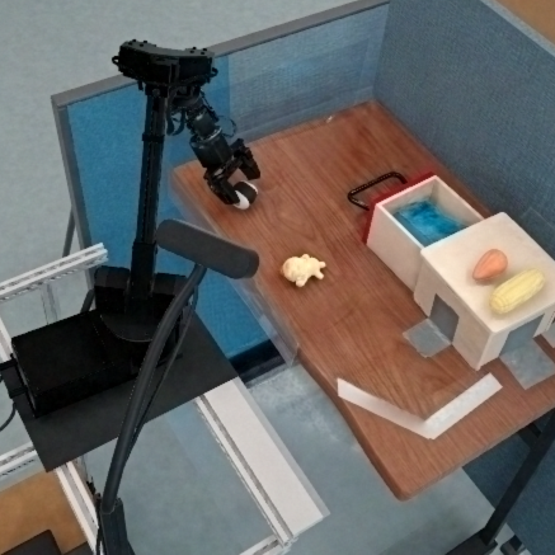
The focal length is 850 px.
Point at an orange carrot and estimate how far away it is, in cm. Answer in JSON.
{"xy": [489, 260], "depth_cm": 107.4}
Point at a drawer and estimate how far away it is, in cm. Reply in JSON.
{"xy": [384, 247], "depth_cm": 121.5}
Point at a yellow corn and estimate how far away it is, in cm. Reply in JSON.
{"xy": [503, 294], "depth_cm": 103.5}
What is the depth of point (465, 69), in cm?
126.1
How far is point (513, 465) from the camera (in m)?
1.524
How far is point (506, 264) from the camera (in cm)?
107.9
